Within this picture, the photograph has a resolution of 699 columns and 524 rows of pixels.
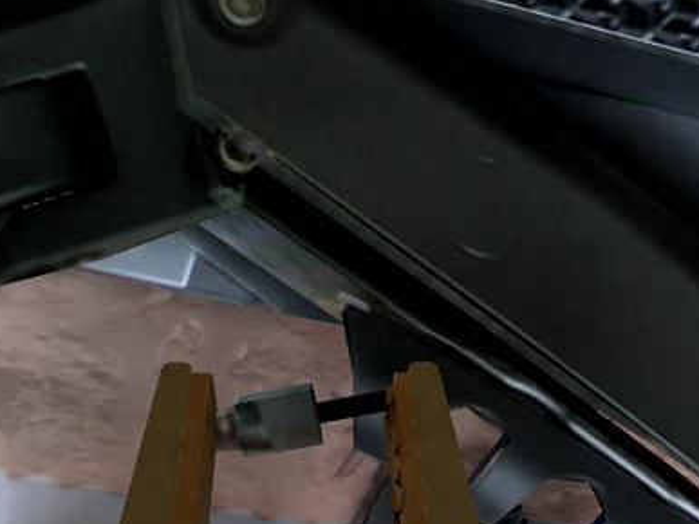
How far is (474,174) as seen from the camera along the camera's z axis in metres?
0.138

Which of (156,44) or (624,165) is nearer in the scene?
(156,44)

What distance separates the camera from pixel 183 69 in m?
0.123

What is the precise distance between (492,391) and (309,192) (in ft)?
0.159

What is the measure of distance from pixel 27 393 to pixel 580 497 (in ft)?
0.538

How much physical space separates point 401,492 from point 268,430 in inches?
0.88

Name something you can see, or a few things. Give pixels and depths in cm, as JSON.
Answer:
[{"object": "small metal cylinder", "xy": [275, 427], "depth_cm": 11.0}]

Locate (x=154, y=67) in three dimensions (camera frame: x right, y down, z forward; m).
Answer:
(-0.033, -0.032, 0.127)

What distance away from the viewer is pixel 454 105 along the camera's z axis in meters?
0.140

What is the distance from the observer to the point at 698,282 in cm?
15.4

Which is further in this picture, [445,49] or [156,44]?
[445,49]

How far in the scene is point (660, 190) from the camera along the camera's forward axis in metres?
0.184

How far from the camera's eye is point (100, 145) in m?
0.128

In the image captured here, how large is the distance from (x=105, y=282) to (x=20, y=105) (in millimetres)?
81

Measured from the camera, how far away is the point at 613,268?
0.143m

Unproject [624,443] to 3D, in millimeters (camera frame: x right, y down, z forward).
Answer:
(52, 35, 148)

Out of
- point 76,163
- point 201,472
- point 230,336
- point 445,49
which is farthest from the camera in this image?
point 230,336

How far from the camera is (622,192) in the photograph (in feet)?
0.497
